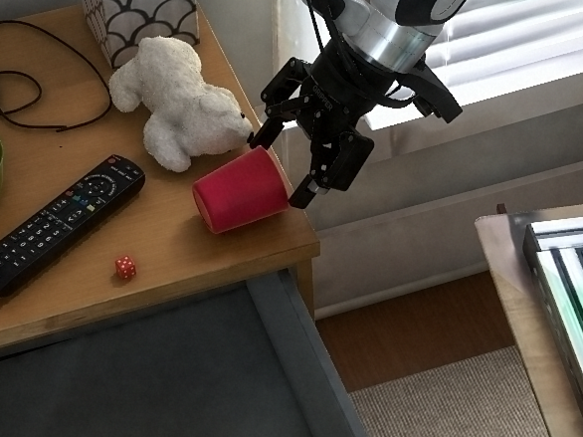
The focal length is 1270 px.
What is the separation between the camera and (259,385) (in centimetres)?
146.3

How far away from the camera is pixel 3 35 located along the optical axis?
153.2 cm

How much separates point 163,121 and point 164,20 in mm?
163

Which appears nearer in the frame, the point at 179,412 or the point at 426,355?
the point at 179,412

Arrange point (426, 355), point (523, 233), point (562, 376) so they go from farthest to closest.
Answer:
point (426, 355) → point (523, 233) → point (562, 376)

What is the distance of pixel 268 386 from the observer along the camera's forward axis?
4.793ft

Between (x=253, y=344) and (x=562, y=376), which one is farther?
(x=253, y=344)

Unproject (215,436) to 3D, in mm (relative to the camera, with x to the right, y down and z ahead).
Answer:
(-85, 243, 1419)

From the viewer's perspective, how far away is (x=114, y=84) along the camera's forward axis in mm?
1403

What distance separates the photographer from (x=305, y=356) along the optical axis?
133.9 centimetres

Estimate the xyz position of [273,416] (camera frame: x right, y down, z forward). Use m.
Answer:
(-0.021, 0.223, 1.433)

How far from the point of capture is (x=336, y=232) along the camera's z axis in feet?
6.90

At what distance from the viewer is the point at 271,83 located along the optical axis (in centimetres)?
131.1

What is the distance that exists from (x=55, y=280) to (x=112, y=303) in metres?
0.07

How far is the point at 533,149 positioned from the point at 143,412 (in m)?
0.97

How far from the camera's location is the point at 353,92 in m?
1.22

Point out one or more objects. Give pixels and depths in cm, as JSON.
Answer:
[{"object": "red cup", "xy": [216, 194], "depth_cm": 126.4}, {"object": "white plush toy", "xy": [150, 81], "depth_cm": 137.2}, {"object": "black remote control", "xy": [45, 239], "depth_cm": 126.6}]

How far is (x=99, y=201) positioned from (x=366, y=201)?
85.6cm
